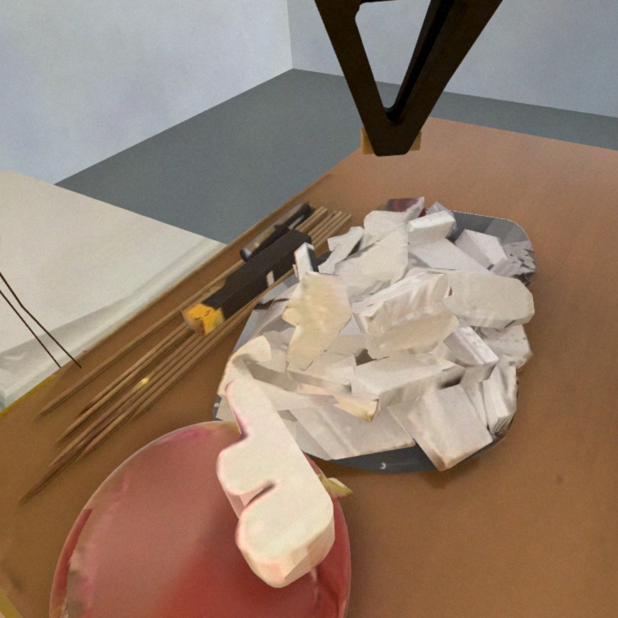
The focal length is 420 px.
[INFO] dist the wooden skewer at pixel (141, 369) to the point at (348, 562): 14.5 cm
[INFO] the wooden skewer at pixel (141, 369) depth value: 22.9 cm
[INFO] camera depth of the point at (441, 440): 17.4 cm
